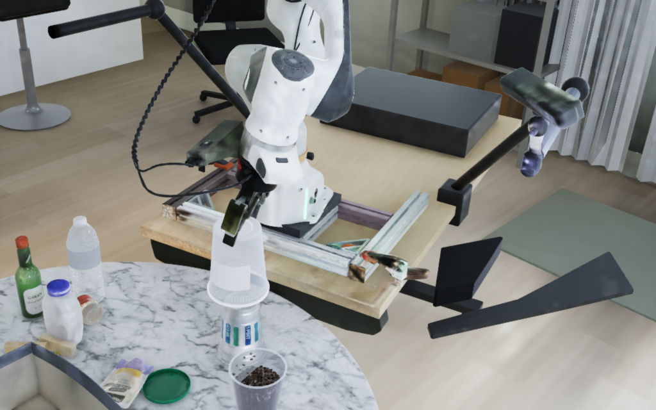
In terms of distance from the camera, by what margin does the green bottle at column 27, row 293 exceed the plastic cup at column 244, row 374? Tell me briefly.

Close to 0.26 meters.

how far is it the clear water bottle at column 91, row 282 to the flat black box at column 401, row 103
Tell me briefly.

~1.15 meters

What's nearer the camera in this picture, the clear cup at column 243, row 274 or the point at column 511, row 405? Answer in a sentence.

The clear cup at column 243, row 274 is closer.

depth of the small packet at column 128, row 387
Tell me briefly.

Approximately 1.34 meters.

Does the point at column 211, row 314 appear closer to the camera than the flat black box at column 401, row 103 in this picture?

Yes

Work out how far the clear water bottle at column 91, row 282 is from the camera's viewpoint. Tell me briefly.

Approximately 1.55 meters.

